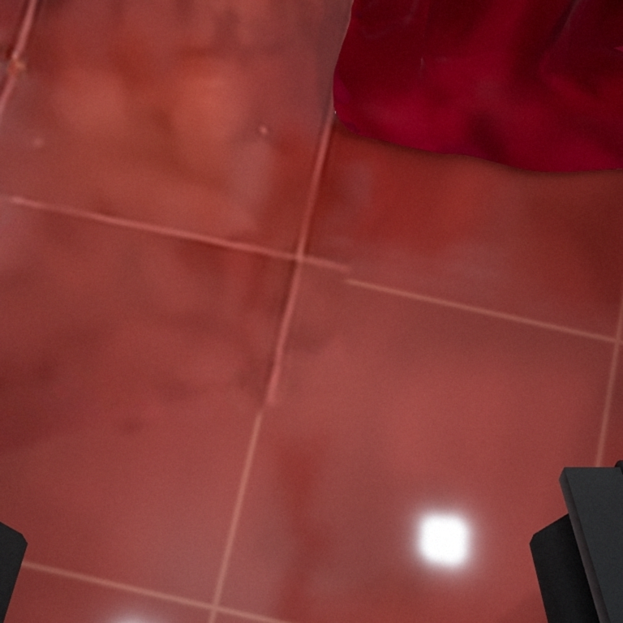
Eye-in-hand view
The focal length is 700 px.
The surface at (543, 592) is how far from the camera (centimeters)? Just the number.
10.2

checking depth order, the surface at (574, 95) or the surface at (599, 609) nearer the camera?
surface at (599, 609)

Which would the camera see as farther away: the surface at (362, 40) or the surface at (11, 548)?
surface at (362, 40)

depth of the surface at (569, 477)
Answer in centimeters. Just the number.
9.3

